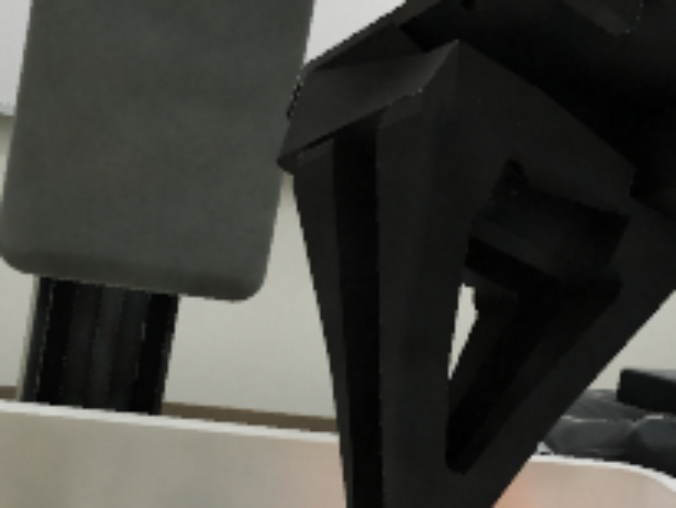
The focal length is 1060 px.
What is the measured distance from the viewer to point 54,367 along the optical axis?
795mm

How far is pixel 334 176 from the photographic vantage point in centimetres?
21.1

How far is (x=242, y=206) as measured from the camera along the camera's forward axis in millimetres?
700

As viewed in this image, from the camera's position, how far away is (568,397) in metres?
0.200

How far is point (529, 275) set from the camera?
23.0cm

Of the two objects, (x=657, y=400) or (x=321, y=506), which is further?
(x=657, y=400)

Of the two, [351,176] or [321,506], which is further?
[321,506]

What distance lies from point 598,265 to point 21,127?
1.739 ft

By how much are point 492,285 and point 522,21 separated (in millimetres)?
59

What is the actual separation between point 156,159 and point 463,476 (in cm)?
51.8

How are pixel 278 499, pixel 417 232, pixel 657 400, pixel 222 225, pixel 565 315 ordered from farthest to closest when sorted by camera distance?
pixel 657 400 → pixel 222 225 → pixel 278 499 → pixel 565 315 → pixel 417 232

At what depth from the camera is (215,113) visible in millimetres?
688

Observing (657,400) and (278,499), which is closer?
(278,499)

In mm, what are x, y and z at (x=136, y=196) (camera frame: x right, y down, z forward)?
(-124, -35, 681)

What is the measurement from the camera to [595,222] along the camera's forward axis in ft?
0.661

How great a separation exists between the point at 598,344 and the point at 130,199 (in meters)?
0.515

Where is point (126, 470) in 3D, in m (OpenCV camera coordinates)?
(-0.067, 0.069, 0.346)

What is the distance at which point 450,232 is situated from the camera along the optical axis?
0.603 ft

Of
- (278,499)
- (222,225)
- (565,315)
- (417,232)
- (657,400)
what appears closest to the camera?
(417,232)

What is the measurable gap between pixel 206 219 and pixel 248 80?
9.2cm

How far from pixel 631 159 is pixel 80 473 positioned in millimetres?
214

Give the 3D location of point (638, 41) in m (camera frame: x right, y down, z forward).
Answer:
(0.055, -0.039, 0.189)

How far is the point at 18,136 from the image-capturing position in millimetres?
667
